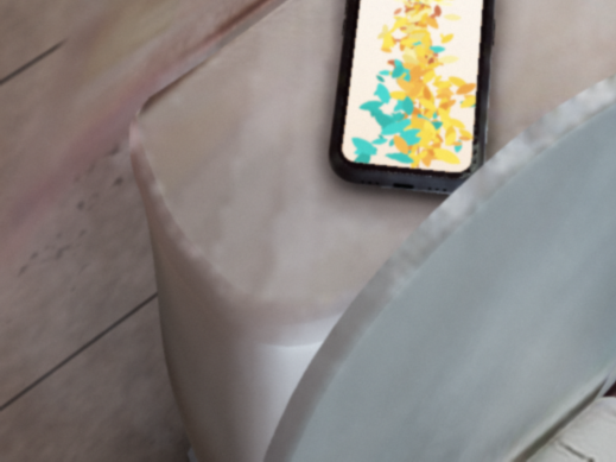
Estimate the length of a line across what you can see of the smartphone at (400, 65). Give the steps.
Physical size: about 8.4 cm
Endpoints: (339, 59), (490, 75)
Apparent size = sqrt((490 - 339)^2 + (75 - 59)^2) = 152 px
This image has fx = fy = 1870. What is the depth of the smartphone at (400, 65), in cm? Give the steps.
Depth = focal length * physical size / apparent size = 1870 * 8.4 / 152 = 103.3 cm
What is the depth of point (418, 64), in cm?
103.7
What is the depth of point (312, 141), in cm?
101.9
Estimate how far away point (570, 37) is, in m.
1.072
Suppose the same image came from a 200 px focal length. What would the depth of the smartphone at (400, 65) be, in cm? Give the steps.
Depth = focal length * physical size / apparent size = 200 * 8.4 / 152 = 11.1 cm
